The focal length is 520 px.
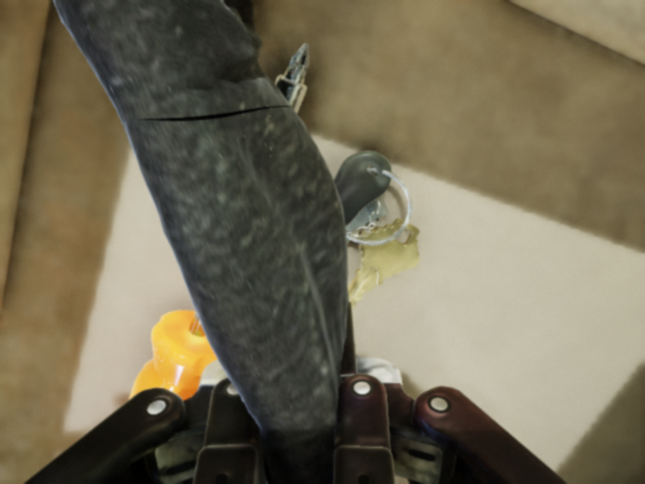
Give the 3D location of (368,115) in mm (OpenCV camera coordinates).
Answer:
(15, -42, 174)

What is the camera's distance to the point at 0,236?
0.17 meters

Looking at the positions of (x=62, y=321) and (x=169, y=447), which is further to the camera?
(x=62, y=321)

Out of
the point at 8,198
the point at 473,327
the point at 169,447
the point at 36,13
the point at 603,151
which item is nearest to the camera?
the point at 169,447

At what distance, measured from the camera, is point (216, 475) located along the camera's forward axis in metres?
0.10

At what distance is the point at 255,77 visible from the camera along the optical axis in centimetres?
13.3

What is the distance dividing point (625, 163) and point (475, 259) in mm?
63

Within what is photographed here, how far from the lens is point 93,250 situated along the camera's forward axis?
0.19m

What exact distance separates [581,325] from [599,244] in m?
0.04

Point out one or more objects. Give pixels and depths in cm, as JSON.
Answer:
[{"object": "keys", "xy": [361, 207], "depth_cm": 17.7}]

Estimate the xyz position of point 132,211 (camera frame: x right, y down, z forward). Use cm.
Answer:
(-6.6, -1.1, 18.1)

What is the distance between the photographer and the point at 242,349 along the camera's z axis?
0.11 m

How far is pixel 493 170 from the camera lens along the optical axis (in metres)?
0.19

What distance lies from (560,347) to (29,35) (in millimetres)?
226

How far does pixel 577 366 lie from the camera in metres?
0.23

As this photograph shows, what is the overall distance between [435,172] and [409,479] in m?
0.10

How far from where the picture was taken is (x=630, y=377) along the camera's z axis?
23.9 cm

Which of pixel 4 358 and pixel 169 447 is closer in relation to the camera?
pixel 169 447
